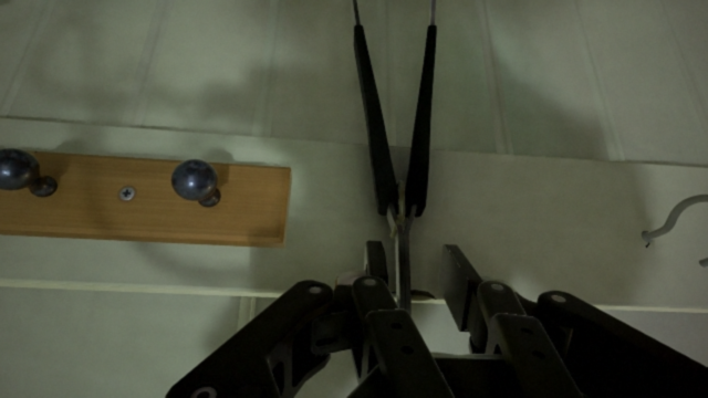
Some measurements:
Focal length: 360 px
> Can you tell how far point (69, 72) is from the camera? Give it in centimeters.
24.5 cm.
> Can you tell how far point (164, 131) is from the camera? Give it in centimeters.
21.1 cm.
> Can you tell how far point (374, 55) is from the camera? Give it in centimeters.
27.4 cm.
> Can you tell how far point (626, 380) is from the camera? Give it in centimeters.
10.3 cm.
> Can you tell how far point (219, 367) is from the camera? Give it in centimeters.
8.2 cm.
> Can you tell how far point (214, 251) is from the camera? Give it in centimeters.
18.9 cm.
